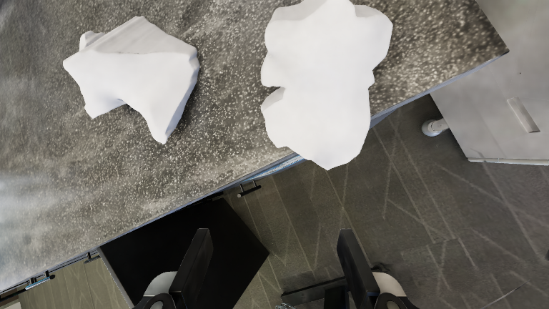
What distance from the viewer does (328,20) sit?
0.334 ft

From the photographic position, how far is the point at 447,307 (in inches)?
32.55

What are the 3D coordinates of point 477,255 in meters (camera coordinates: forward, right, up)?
(0.794, 0.884, -0.439)

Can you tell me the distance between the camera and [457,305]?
0.815m

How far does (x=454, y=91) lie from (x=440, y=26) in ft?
2.463

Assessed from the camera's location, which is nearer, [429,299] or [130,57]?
[130,57]

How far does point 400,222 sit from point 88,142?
45.27 inches

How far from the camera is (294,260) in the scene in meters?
1.064

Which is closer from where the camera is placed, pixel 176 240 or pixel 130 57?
pixel 130 57

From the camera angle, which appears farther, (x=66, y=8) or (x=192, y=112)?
(x=66, y=8)

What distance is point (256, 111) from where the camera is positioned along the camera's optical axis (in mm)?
205

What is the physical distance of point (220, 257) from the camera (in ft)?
2.786

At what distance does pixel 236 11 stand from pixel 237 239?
1.030m

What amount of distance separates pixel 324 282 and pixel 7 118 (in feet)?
4.283

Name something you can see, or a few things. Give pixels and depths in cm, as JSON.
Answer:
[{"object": "crumpled white paper", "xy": [325, 67], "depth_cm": 11.1}]

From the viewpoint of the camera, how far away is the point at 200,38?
0.229 m

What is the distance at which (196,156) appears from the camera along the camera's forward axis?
9.13 inches

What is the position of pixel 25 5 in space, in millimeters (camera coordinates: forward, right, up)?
(369, -503, 301)
